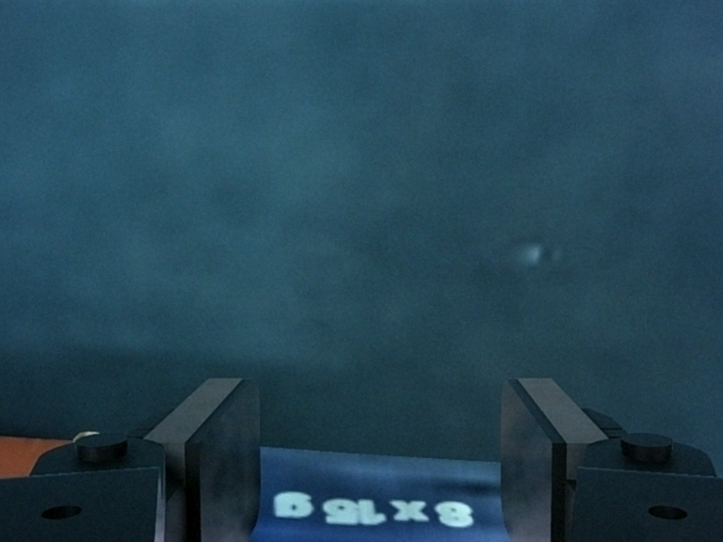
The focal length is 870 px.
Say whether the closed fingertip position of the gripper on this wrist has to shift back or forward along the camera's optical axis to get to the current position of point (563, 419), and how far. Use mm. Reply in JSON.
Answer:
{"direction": "back", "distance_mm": 23}

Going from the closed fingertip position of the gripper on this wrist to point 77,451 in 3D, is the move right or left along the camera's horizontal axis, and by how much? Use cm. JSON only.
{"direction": "left", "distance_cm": 3.0}

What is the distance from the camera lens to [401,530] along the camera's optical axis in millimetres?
132

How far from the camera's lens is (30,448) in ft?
0.790

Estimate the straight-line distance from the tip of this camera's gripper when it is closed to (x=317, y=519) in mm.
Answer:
16

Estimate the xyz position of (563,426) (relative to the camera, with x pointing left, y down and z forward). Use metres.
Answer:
(-0.023, 0.018, 0.099)

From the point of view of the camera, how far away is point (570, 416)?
104mm

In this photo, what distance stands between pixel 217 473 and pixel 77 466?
23 millimetres

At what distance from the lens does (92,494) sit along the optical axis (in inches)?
2.39

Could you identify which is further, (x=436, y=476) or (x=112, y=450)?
(x=436, y=476)

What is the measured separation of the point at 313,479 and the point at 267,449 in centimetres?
1.0

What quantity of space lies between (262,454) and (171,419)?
43 mm

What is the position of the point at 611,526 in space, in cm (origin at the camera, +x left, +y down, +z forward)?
(-1.6, 1.6, 5.4)

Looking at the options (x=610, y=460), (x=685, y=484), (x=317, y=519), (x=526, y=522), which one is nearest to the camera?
(x=685, y=484)

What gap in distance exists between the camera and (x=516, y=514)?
0.117 m

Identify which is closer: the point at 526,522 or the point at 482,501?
the point at 526,522

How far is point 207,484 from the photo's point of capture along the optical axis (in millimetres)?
98

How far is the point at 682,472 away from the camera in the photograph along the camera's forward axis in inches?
3.12

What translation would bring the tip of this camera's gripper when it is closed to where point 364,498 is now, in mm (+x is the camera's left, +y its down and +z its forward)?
(2, 9, 12)

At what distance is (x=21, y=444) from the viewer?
0.242m

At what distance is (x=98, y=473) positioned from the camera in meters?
0.065

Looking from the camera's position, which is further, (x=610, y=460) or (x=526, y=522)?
(x=526, y=522)

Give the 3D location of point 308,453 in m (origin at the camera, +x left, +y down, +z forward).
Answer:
(0.009, 0.031, 0.146)

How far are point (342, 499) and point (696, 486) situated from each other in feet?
0.273

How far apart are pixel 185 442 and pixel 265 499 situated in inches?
1.75

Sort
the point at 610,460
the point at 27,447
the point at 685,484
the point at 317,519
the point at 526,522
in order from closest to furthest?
1. the point at 685,484
2. the point at 610,460
3. the point at 526,522
4. the point at 317,519
5. the point at 27,447
